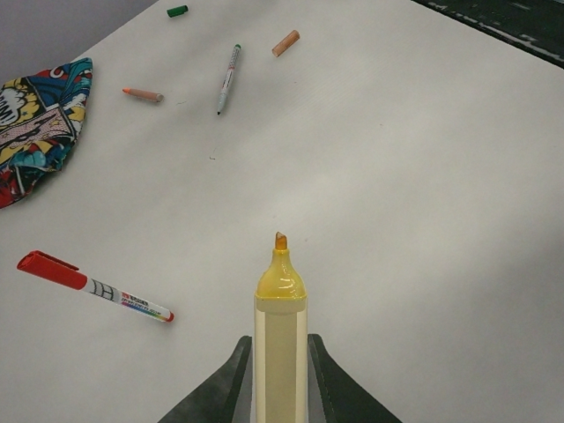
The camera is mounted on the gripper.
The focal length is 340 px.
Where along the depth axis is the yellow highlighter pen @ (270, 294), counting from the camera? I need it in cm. 14.5 cm
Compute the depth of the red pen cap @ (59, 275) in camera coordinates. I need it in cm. 21.6 cm
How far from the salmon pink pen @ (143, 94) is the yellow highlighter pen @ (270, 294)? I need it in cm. 47.4 cm
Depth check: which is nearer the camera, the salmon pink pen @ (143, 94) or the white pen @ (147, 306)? the white pen
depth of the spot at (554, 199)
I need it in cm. 25.0 cm
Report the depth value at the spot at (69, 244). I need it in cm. 42.1 cm
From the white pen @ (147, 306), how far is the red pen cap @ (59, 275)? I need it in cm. 8.3 cm
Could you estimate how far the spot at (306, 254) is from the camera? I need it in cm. 30.0 cm
